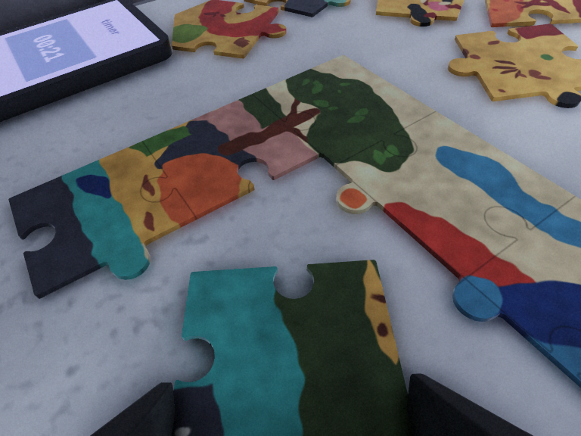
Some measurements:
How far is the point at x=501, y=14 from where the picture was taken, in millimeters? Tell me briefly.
224 mm from the camera.
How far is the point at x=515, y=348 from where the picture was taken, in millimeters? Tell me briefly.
109 mm from the camera.
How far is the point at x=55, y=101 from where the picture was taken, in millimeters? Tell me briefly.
189 mm from the camera.
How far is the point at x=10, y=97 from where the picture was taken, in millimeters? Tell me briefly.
176 mm from the camera.
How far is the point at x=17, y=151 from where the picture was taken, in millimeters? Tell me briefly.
166 mm from the camera.
